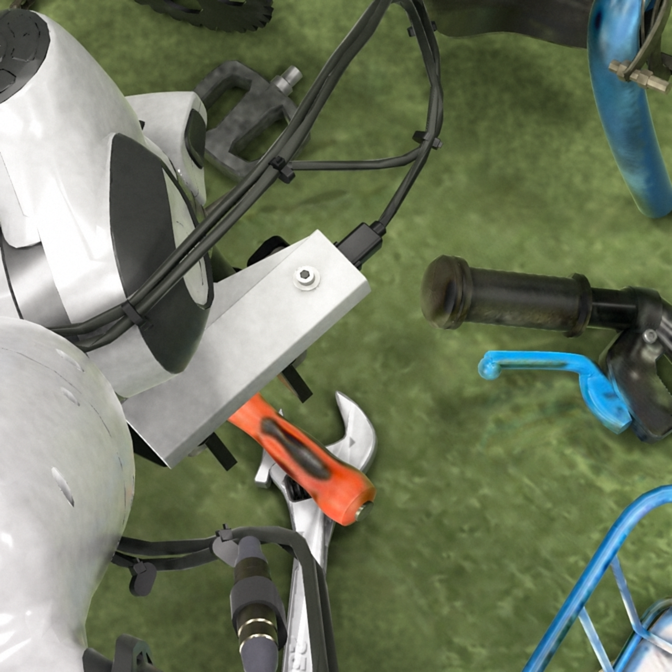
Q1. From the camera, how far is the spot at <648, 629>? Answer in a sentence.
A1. The spot at <648, 629> is at a depth of 4.8 feet.

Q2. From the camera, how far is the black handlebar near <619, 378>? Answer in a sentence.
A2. The black handlebar near <619, 378> is at a depth of 4.8 feet.

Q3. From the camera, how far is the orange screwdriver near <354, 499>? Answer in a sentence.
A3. The orange screwdriver near <354, 499> is at a depth of 4.8 feet.

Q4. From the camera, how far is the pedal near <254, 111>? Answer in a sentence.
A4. The pedal near <254, 111> is at a depth of 5.2 feet.

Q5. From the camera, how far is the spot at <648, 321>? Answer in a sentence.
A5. The spot at <648, 321> is at a depth of 4.9 feet.

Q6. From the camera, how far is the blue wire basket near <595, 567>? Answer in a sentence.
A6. The blue wire basket near <595, 567> is at a depth of 4.3 feet.

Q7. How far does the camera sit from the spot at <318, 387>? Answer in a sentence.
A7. From the look of it, the spot at <318, 387> is 5.0 feet from the camera.

